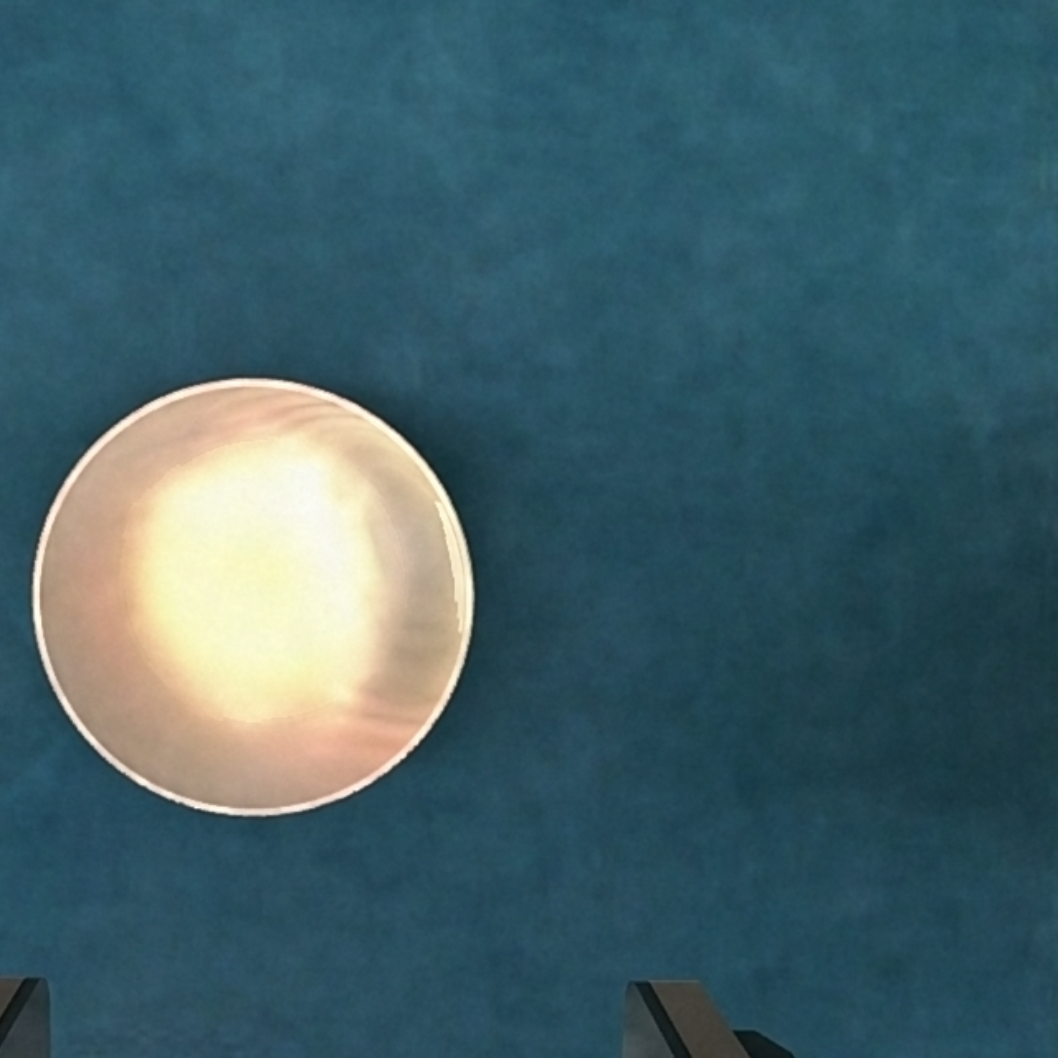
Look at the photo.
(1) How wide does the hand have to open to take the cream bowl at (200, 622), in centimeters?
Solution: 11.9 centimeters.
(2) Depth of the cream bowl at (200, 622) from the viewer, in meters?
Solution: 0.438 meters.
